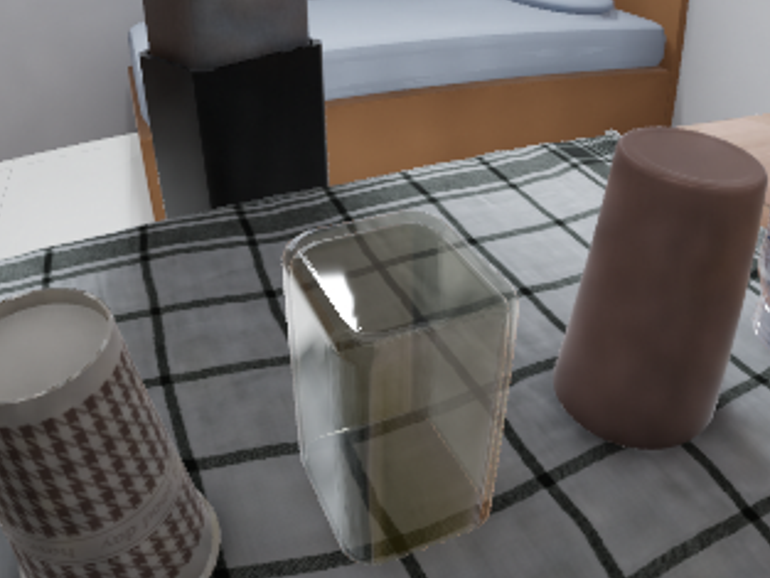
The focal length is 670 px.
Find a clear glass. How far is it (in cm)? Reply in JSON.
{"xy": [429, 431], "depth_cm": 17.9}
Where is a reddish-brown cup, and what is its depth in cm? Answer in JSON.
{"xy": [675, 328], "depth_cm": 21.4}
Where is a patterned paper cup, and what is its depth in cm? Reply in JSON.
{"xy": [50, 407], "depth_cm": 14.6}
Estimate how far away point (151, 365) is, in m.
0.300
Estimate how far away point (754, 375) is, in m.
0.270
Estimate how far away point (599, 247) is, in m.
0.233
